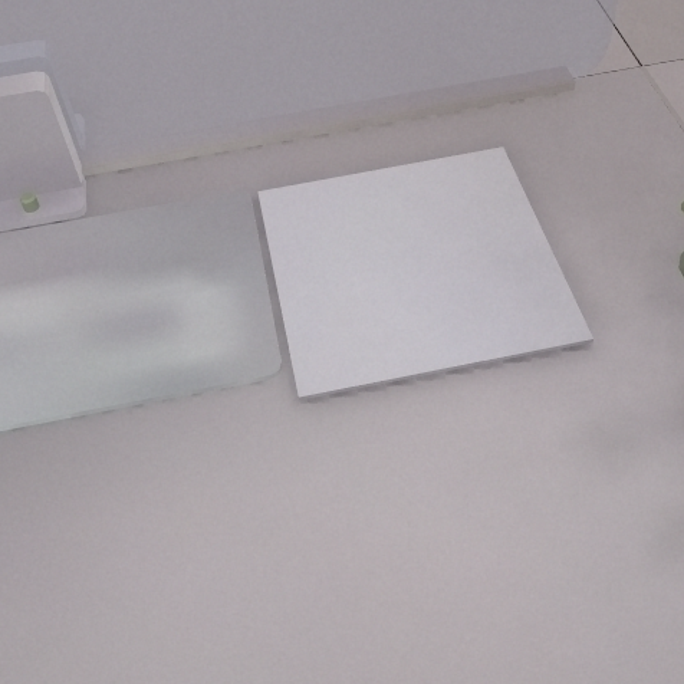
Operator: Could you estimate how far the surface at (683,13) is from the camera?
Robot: ~37.7 centimeters
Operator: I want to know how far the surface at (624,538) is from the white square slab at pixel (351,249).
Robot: ~12.3 centimeters
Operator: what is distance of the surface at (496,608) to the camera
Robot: ~23.2 centimeters
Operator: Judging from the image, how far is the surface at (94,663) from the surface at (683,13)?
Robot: ~32.3 centimeters
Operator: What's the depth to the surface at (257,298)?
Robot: ~29.6 centimeters
